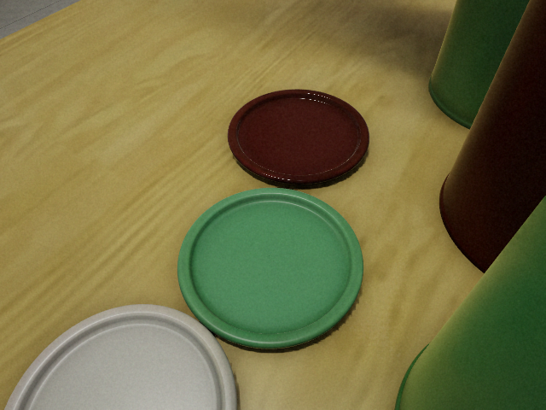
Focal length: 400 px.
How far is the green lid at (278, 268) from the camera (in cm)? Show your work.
Real size ≈ 8.6 cm
Endpoints: (177, 268), (363, 268)
Size in the image = 363 − 177 = 186 px
Depth = focal length × real size ÷ size in the image = 400 × 8.6 ÷ 186 = 18.5 cm
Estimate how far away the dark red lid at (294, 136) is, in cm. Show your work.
Real size ≈ 8.6 cm
Endpoints: (227, 136), (369, 136)
Size in the image = 369 − 227 = 142 px
Depth = focal length × real size ÷ size in the image = 400 × 8.6 ÷ 142 = 24.2 cm
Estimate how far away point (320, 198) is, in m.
0.222
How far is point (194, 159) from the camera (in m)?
0.244
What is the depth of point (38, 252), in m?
0.202
